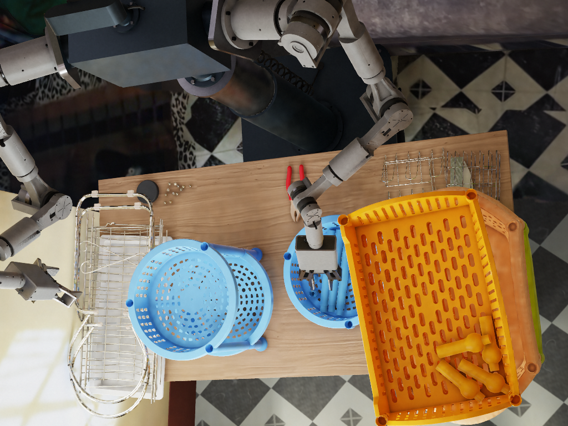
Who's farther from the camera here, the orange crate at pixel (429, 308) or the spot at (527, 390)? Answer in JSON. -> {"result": "spot at (527, 390)"}
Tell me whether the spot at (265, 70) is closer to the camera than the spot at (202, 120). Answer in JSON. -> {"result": true}
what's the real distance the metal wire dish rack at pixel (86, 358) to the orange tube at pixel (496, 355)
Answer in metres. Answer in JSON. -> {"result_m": 1.19}
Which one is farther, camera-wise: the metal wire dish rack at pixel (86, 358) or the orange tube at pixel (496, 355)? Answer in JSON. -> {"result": "metal wire dish rack"}
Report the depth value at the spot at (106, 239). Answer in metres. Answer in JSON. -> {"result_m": 2.63}
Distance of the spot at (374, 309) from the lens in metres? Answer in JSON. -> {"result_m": 1.95}
